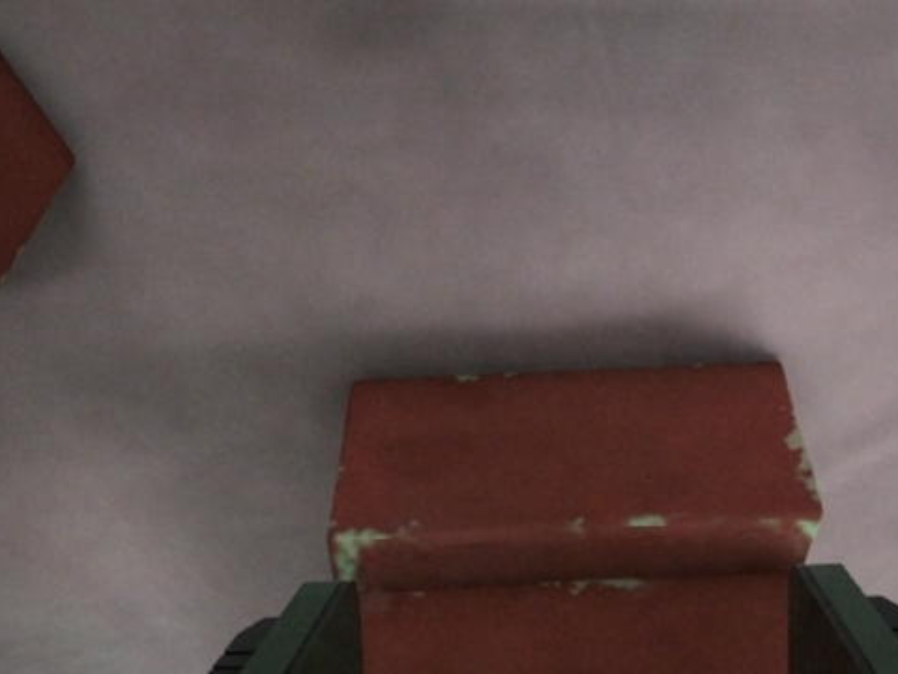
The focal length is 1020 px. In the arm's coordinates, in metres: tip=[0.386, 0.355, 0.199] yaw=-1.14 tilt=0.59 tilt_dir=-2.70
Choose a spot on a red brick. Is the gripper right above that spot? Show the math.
Red brick: at (749, 478)
Going straight down, the gripper lands at: (560, 190)
Offset right in the picture ≈ 0.041 m
Offset up in the picture ≈ -0.054 m
Picture right, in the arm's axes = (cos(yaw), sin(yaw)) = (cos(-1.14), sin(-1.14)) = (0.418, -0.909)
Picture up, in the arm's axes = (-sin(yaw), cos(yaw)) = (0.909, 0.418)
Move = offset right * picture right + offset up * picture up = 0.041 * (0.418, -0.909) + (-0.054) * (0.909, 0.418) = (-0.032, -0.060) m
Goal = tip + move = (0.386, 0.355) + (-0.032, -0.060) = (0.354, 0.295) m
Length of the move = sqrt((-0.032)^2 + (-0.060)^2) = 0.068 m
Lined up (within 0.02 m)? 0.068 >= 0.02, so no
